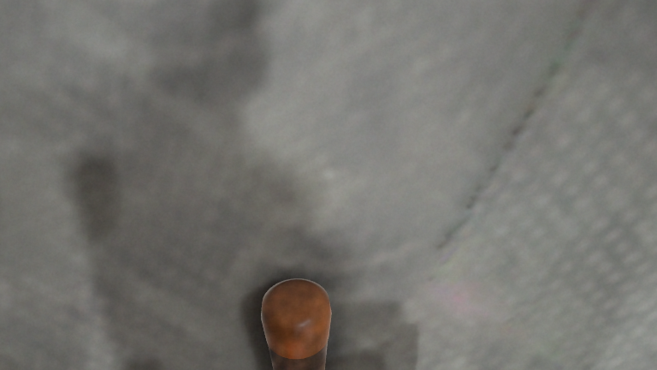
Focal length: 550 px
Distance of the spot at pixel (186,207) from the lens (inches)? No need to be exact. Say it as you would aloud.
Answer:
four inches
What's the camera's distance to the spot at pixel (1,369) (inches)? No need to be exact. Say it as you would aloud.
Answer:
five inches
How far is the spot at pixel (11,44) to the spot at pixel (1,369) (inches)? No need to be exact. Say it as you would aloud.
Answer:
three inches
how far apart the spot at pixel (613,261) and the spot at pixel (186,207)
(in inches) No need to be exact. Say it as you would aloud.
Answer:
three inches
